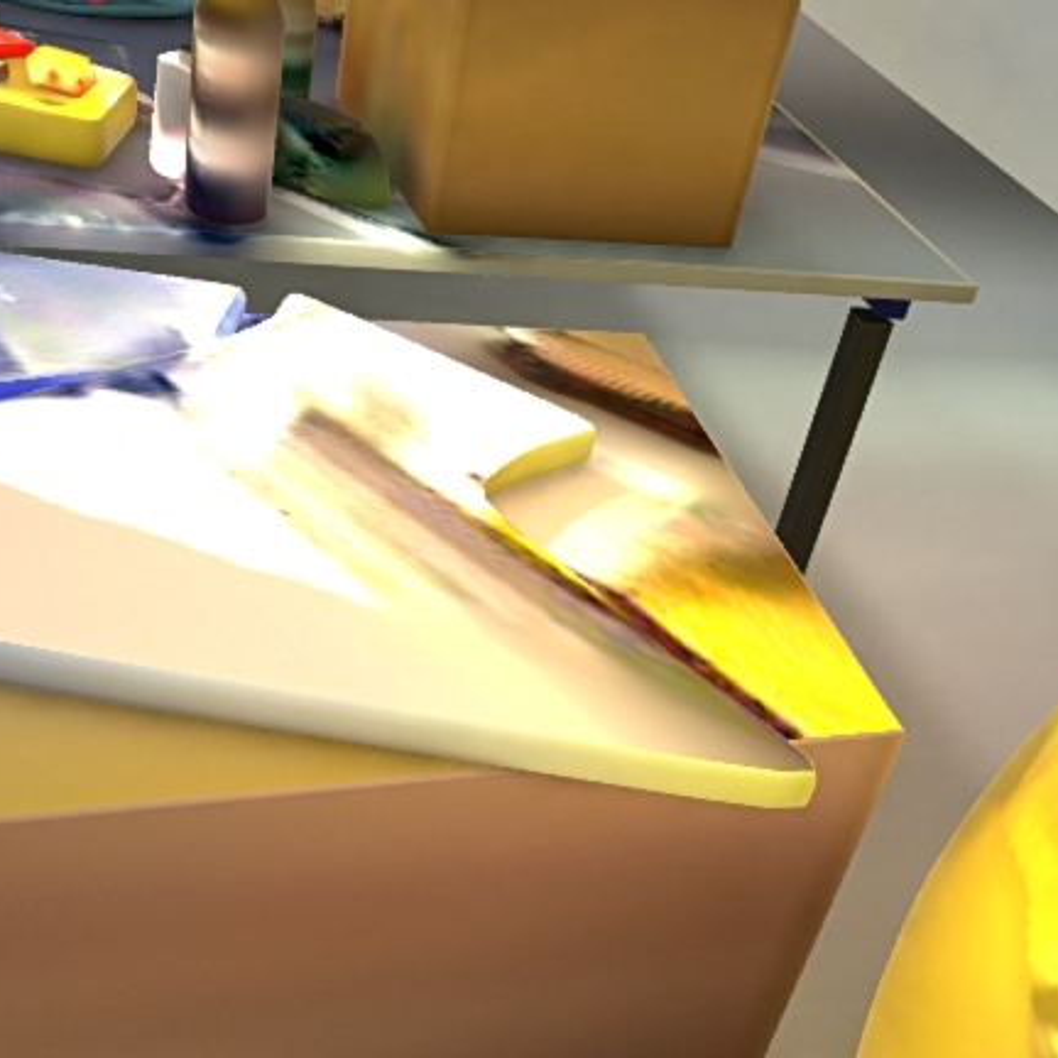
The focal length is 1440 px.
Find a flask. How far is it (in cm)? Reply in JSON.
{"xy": [221, 162], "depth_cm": 105.9}
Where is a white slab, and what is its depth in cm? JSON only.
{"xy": [297, 537], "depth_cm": 81.7}
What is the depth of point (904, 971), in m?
0.992
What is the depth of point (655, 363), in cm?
117.4
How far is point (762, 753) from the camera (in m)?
0.777
